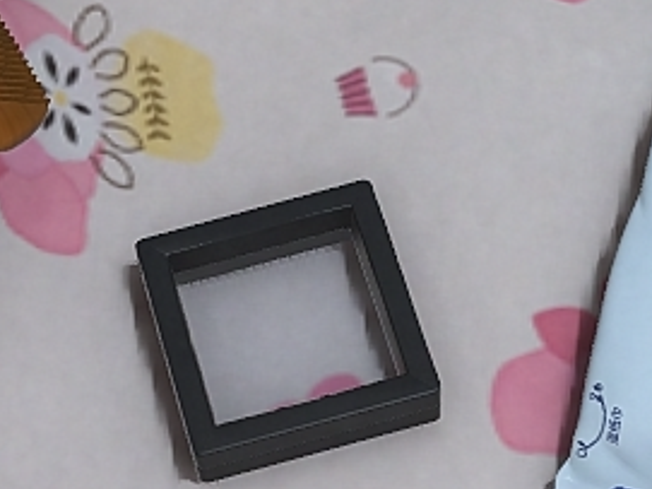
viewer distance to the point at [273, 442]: 65.8 cm
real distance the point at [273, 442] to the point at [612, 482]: 9.1 cm
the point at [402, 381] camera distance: 66.1 cm
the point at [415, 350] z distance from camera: 66.6 cm
